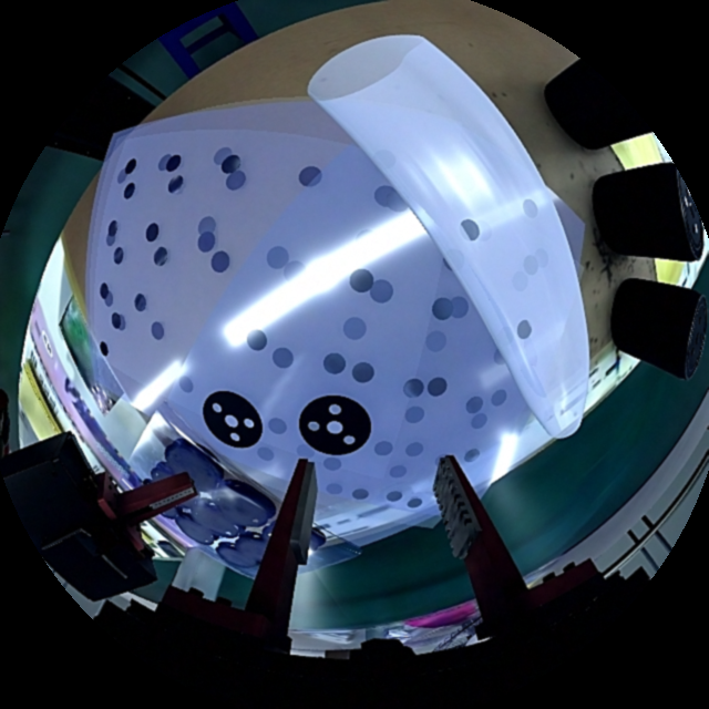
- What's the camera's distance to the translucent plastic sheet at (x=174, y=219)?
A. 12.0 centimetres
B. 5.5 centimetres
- A
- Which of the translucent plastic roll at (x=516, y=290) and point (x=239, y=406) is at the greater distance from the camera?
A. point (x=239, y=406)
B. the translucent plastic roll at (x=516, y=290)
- A
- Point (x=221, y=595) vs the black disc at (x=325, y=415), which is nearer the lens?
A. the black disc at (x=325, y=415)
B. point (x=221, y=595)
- A
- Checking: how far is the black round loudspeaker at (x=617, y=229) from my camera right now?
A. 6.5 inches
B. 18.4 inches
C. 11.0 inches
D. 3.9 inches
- D
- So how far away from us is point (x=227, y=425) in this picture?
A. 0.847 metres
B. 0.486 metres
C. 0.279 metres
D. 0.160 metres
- D
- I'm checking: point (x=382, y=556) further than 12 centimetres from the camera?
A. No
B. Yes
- B
